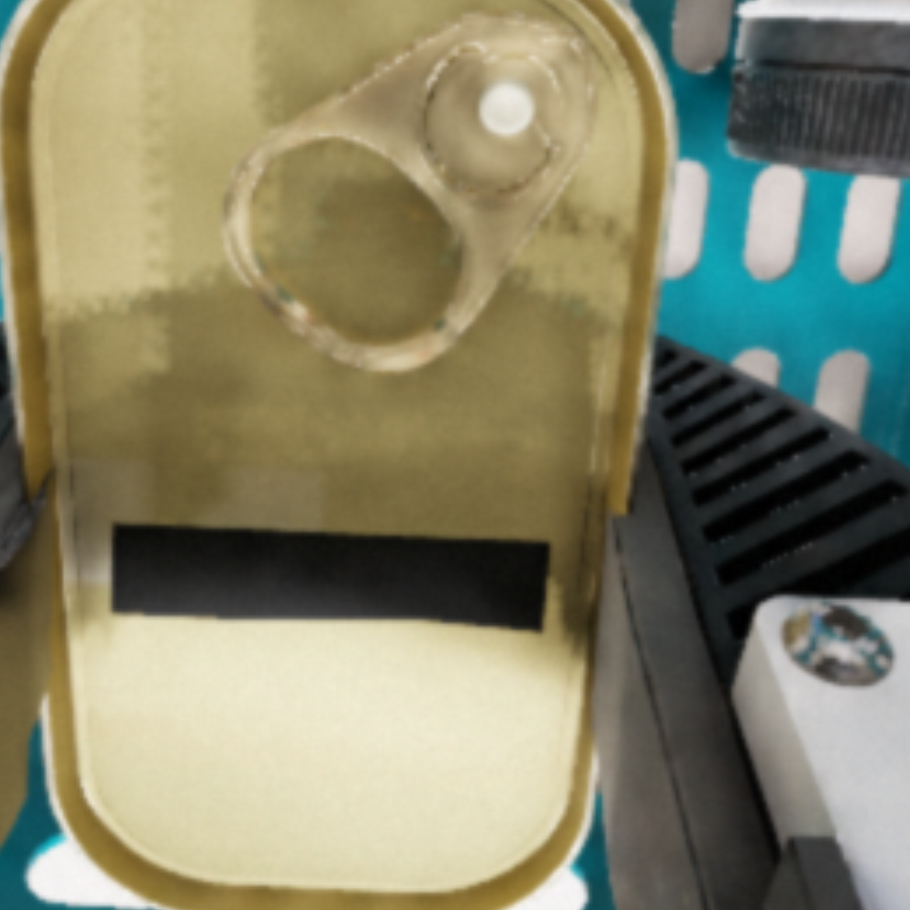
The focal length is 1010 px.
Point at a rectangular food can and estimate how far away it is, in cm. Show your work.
Location: (260, 600)
Opposite edges: (14, 405), (643, 440)
Size in pixels = sqrt((643 - 14)^2 + (440 - 405)^2) = 630 px
Actual size ≈ 5.6 cm
Distance = focal length * actual size / size in pixels = 1010 * 5.6 / 630 = 9.0 cm
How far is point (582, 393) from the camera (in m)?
0.091
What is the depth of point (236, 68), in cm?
8.2
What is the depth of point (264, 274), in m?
0.086
